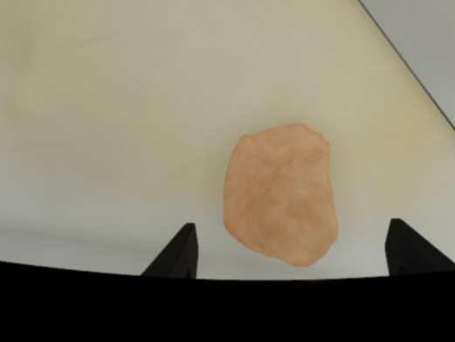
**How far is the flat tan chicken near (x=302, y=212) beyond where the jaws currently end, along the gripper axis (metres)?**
Still 0.009 m.

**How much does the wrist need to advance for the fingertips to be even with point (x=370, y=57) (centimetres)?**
I'd say 4.9 cm.

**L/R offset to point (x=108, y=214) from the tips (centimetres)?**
Something like 7.0 cm left.

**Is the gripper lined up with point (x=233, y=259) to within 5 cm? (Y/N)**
Y

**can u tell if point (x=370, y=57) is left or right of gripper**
Right!

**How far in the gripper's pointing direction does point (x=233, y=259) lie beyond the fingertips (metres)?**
Close to 0.010 m.

